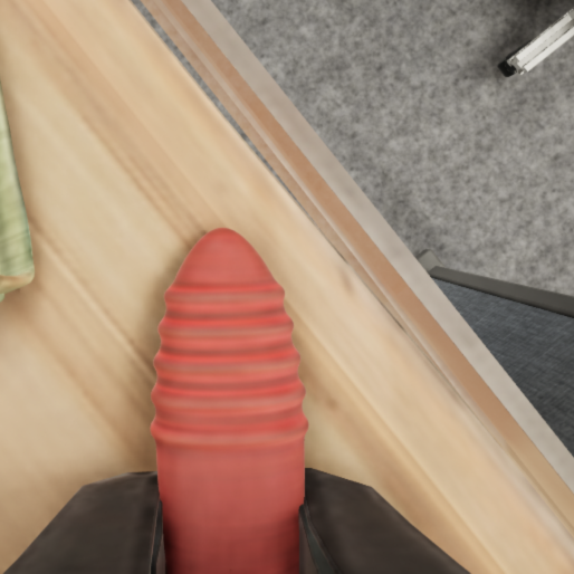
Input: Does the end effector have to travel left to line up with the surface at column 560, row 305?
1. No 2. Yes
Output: 1.
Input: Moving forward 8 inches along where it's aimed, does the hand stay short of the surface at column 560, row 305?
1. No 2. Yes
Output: 2.
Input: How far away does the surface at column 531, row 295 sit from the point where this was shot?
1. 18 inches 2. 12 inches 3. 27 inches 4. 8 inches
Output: 1.
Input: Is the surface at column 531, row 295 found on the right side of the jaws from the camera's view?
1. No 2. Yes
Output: 2.
